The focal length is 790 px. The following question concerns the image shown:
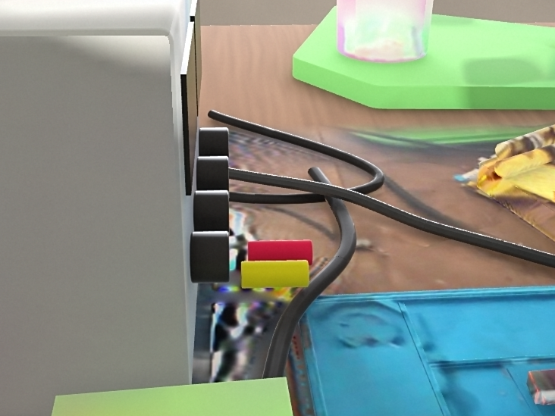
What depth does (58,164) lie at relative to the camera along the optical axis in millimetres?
252

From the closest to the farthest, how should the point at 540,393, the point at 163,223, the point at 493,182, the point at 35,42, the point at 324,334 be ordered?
the point at 35,42
the point at 163,223
the point at 540,393
the point at 324,334
the point at 493,182

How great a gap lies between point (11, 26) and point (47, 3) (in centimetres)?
2.9

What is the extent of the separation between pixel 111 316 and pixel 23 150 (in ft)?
0.23

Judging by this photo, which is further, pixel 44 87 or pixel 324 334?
pixel 324 334

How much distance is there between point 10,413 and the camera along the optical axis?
0.980 ft

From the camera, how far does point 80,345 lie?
0.937 ft

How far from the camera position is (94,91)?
0.789ft

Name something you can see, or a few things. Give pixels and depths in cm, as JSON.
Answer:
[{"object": "black cable", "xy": [409, 220], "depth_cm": 43.2}, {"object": "green tray", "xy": [494, 53], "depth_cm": 66.4}]

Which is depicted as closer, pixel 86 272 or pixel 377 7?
pixel 86 272

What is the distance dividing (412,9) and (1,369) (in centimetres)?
44.2

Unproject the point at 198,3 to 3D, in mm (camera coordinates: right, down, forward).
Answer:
(-37, -95, 361)

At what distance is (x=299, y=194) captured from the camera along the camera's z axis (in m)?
0.46

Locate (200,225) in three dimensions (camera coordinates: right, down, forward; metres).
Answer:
(-0.032, 0.007, 0.330)

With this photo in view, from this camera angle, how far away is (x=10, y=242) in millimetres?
264

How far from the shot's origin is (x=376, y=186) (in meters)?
0.47

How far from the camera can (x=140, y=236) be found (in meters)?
0.27

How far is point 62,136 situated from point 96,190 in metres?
0.02
